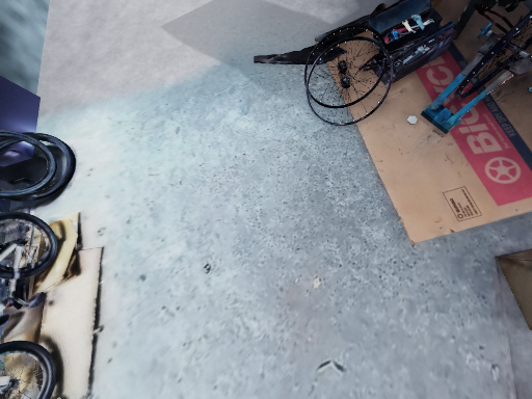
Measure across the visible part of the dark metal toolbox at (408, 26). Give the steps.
Actual size ≈ 40.0 cm
Edges: (396, 3), (428, 62)
Size in pixels = √((428 - 396)² + (62 - 3)²) = 67 px
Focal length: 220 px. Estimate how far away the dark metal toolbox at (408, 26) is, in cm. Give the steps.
Distance = focal length · actual size / size in pixels = 220 · 40.0 / 67 = 131.3 cm
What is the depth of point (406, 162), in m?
1.294
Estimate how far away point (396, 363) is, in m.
1.094
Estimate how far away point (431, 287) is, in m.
1.131
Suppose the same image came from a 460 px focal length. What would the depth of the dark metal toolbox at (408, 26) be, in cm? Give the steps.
Distance = focal length · actual size / size in pixels = 460 · 40.0 / 67 = 274.6 cm
